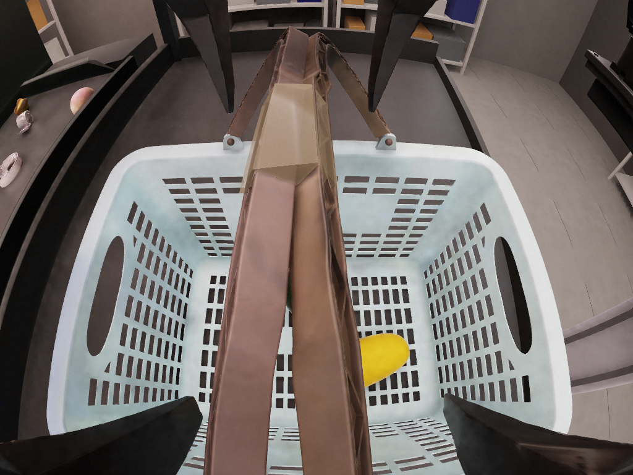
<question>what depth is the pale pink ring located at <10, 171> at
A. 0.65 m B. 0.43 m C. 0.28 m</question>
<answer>B. 0.43 m</answer>
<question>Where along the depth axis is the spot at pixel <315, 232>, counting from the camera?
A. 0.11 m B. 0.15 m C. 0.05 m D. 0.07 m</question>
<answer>D. 0.07 m</answer>
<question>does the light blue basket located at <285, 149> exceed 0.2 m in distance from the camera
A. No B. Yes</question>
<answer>A. No</answer>
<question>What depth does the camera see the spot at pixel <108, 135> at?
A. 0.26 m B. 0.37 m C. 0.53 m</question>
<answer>C. 0.53 m</answer>
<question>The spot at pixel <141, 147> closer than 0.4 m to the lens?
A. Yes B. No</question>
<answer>B. No</answer>
